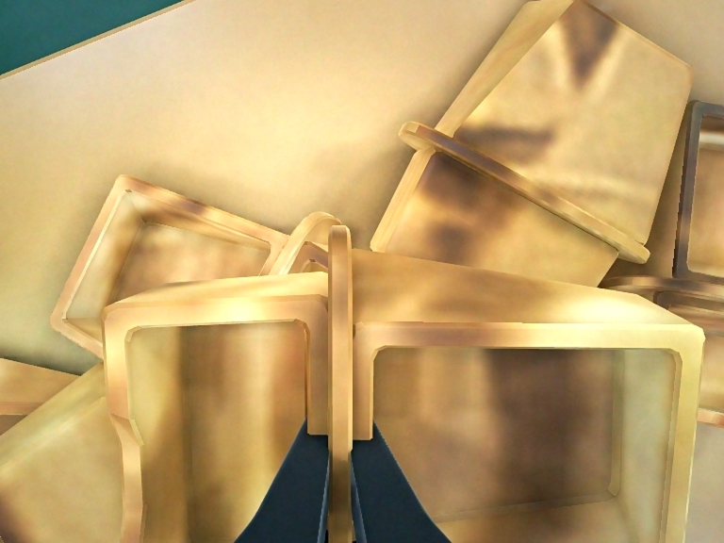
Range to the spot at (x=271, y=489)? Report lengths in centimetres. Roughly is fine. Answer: 8 cm
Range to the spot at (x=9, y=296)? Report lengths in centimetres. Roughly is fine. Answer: 19 cm
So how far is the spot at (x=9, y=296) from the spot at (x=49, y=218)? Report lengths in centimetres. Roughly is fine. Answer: 3 cm
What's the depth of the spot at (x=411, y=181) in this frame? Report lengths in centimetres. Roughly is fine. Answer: 16 cm
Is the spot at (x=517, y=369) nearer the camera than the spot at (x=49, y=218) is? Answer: Yes
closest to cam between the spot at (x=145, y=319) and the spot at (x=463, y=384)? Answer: The spot at (x=145, y=319)
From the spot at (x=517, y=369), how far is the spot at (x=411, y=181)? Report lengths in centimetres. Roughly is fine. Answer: 7 cm
